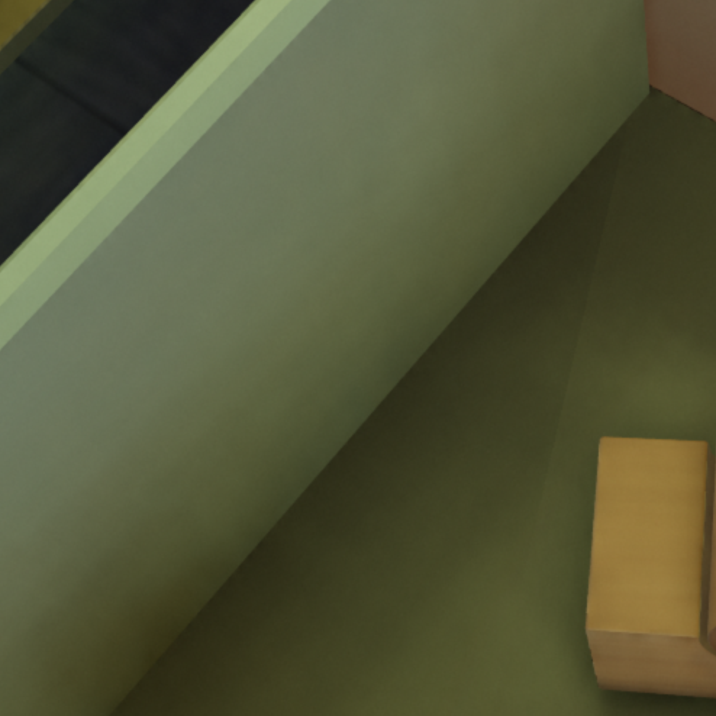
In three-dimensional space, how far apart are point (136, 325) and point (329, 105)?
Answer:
3.8 cm.
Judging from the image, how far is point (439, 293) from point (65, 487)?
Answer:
8.1 cm.
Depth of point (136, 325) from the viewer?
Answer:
21.2 cm.
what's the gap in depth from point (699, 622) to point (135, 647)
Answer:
3.5 cm.
